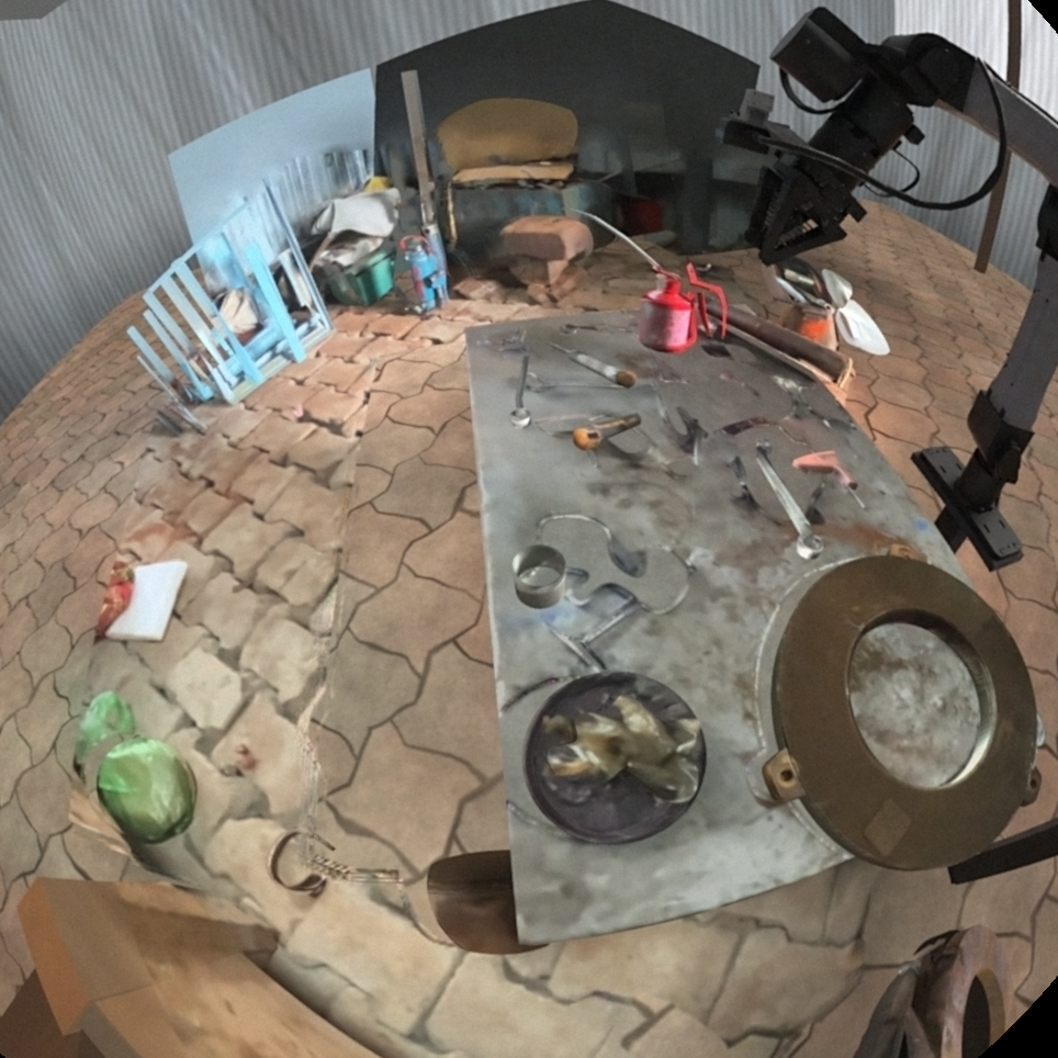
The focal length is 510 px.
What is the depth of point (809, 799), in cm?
29.0
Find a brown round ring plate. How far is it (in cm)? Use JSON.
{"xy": [801, 702], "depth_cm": 34.4}
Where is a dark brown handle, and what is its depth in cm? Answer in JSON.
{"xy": [809, 351], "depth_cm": 68.1}
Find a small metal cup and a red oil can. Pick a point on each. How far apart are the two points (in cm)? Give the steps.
Small metal cup: pixel (532, 587), depth ≈ 44.8 cm
Red oil can: pixel (673, 310), depth ≈ 71.6 cm
Offset in the image plane ≈ 45.0 cm
Depth offset = 71.6 − 44.8 = 26.8 cm
Straight-line distance = √(offset in the image plane² + depth offset²) = √(45.0² + 26.8²) = 52.4 cm
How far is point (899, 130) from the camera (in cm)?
23.4
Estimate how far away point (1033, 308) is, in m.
0.283
